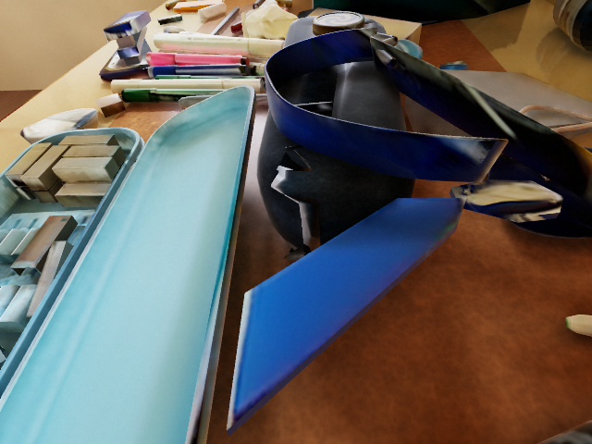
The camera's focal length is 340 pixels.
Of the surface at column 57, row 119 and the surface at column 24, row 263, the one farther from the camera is the surface at column 57, row 119.
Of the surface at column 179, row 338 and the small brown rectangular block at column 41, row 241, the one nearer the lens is the surface at column 179, row 338.
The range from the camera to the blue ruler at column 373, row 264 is 100 millimeters.
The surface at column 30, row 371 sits 111 millimeters from the camera.
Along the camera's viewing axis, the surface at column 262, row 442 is 113 millimeters out.
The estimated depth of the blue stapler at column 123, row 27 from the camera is 324 millimeters.
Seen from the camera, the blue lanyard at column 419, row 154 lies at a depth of 109 millimeters.
